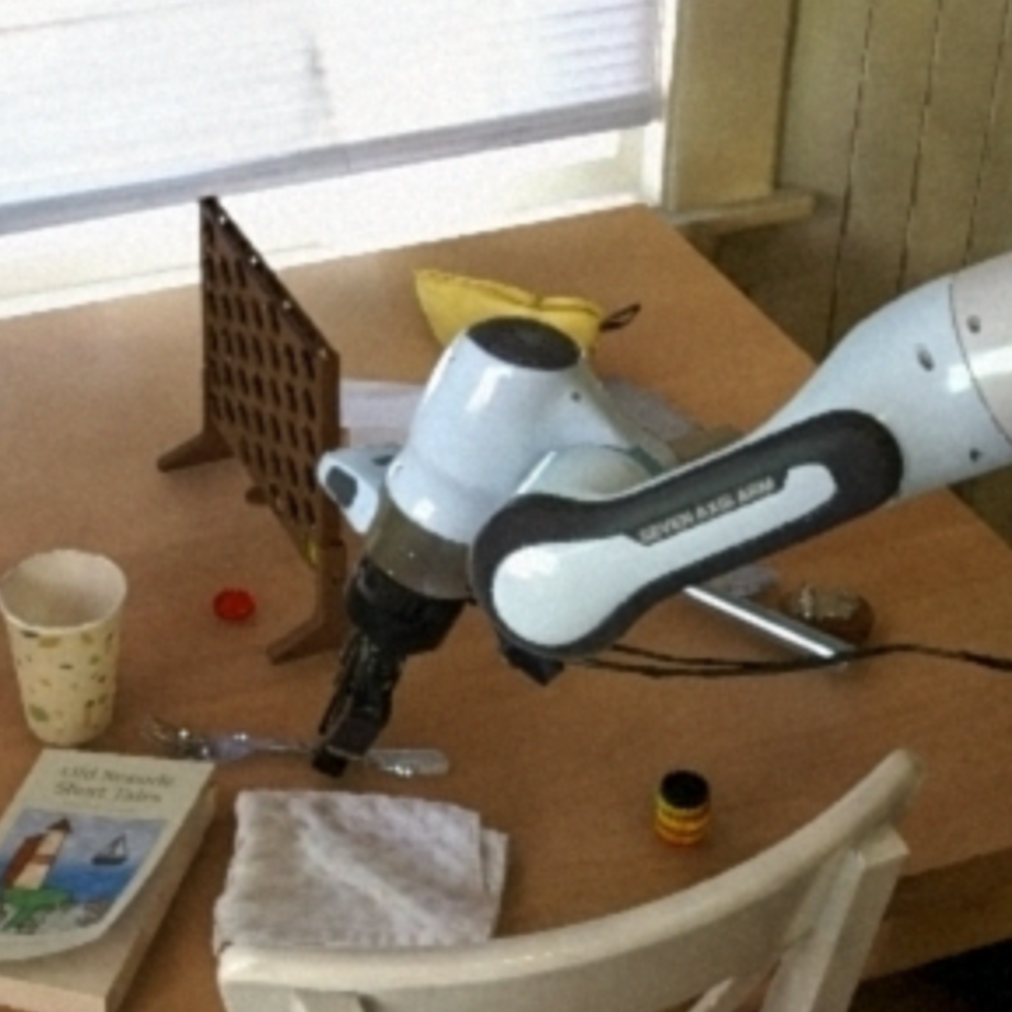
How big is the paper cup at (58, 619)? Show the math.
Physical span ≈ 13.0 cm
Endpoints: (42, 738), (68, 550)
Apparent span = √((68 − 42)² + (738 − 550)²) = 190 px
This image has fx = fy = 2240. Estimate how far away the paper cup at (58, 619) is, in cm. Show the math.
Depth = focal length × physical span ÷ apparent span = 2240 × 13.0 ÷ 190 = 153.3 cm
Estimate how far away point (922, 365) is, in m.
1.209
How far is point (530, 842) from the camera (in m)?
1.461
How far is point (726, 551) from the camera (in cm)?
123.1
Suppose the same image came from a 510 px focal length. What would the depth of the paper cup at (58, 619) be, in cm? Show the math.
Depth = focal length × physical span ÷ apparent span = 510 × 13.0 ÷ 190 = 34.9 cm
